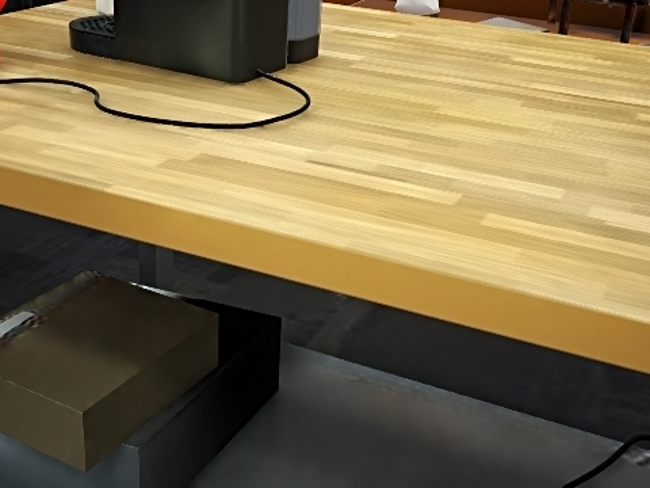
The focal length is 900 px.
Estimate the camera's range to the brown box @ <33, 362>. ~1172 millimetres
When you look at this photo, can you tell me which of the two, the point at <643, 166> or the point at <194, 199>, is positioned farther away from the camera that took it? the point at <643, 166>
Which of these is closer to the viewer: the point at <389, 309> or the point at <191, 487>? the point at <191, 487>
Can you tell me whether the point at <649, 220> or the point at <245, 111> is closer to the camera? the point at <649, 220>
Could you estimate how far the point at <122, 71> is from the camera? ~1072 millimetres
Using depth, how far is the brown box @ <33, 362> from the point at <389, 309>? ~1078 millimetres
